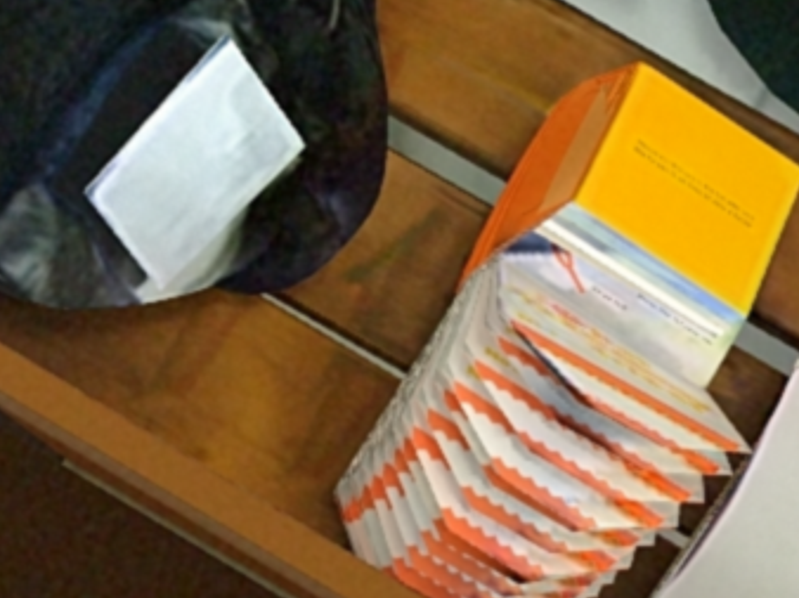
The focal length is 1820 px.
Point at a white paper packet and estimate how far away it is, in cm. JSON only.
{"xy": [185, 190], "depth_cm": 78.0}
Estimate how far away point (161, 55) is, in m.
0.788
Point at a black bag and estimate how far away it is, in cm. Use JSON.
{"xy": [31, 98], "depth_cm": 76.4}
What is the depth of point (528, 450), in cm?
71.3
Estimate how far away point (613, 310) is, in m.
0.798
